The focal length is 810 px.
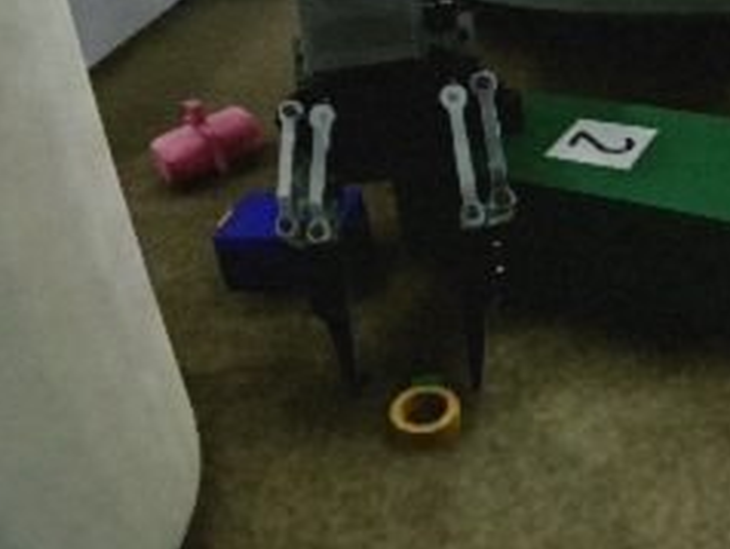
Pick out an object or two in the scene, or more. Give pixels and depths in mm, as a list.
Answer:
- pink block (179,157): 516 mm
- emerald ring (434,391): 313 mm

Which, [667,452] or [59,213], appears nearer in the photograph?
[59,213]

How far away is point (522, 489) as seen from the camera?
27.5 cm

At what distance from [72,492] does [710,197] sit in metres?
0.25

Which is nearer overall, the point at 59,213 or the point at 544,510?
the point at 59,213

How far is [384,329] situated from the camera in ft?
1.20

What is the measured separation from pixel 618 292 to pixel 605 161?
0.06 metres

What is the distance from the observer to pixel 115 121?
680 mm

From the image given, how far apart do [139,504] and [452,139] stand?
17.7 cm

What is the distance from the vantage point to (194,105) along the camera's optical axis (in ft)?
1.71

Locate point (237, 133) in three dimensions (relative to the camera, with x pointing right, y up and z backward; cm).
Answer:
(-8.4, 9.4, -53.0)

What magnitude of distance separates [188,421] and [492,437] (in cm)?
11.4

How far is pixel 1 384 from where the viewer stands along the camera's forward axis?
0.19 meters

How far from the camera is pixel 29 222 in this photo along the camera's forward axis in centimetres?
18.9

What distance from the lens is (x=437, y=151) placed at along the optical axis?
31.2cm

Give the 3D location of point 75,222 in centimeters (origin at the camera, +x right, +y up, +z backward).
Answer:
(-7.8, 1.4, -20.9)

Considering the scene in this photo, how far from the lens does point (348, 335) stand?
308 mm

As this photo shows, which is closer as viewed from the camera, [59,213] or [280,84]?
[59,213]
